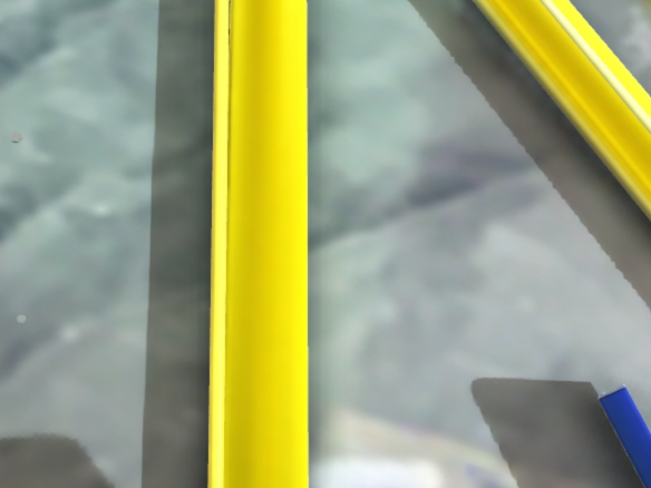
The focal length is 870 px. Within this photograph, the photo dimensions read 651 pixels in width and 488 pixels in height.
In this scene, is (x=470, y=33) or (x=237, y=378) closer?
(x=237, y=378)

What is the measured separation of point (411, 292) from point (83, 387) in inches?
2.13

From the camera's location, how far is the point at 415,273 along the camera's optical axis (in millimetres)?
141

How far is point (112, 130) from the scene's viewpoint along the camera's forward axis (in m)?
0.147

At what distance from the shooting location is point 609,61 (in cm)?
14.0

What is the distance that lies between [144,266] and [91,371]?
1.8 centimetres

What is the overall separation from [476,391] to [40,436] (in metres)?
0.068

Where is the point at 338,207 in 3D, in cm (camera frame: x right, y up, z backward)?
(0.2, 0.6, -14.4)

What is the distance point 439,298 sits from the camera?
0.141m

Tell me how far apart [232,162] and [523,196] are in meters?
0.049

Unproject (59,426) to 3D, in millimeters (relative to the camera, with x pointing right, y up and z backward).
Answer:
(-41, -28, -134)

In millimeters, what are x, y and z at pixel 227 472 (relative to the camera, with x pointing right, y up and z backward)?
(-14, -32, -124)

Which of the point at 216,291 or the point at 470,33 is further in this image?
the point at 470,33

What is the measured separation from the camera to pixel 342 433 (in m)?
0.134

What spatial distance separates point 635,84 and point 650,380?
47 mm

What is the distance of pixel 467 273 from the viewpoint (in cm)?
14.2

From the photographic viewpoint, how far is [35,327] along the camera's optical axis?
0.137m

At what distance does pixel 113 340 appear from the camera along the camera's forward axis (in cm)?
13.7

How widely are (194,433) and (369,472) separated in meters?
0.027

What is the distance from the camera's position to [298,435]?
0.415 feet
